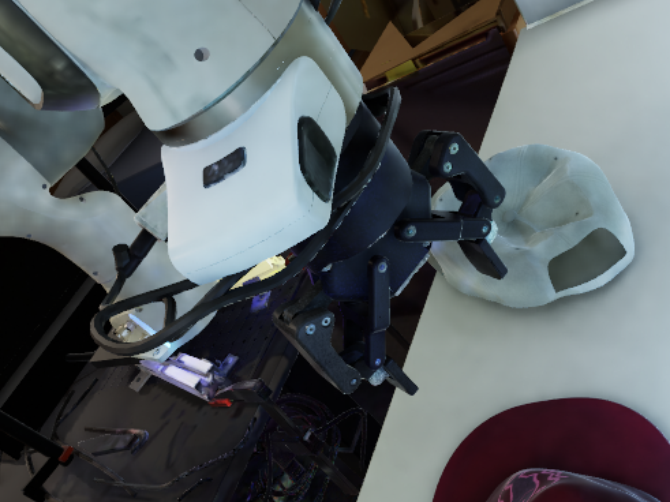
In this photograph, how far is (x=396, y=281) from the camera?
1.084 ft

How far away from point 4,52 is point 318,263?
0.163 metres

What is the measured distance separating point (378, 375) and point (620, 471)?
0.664 ft

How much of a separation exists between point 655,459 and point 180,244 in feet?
1.189

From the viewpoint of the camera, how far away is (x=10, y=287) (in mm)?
1187

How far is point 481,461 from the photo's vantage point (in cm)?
48.0

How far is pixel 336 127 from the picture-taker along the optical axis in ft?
0.787

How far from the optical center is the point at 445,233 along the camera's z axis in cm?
33.3

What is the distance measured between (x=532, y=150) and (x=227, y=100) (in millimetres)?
469

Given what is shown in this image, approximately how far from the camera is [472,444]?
0.499 meters

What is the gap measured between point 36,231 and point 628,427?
704mm

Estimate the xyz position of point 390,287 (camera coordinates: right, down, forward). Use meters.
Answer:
(0.031, 0.021, 0.329)

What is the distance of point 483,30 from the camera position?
4.334 ft

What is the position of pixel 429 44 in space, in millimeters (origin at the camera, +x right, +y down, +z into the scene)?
(207, -454, 1359)

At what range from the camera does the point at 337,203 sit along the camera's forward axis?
23.4 cm

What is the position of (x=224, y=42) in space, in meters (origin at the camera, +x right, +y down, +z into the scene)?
(-0.040, -0.074, 0.217)

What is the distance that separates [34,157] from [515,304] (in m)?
0.596

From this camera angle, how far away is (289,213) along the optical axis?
0.669 ft
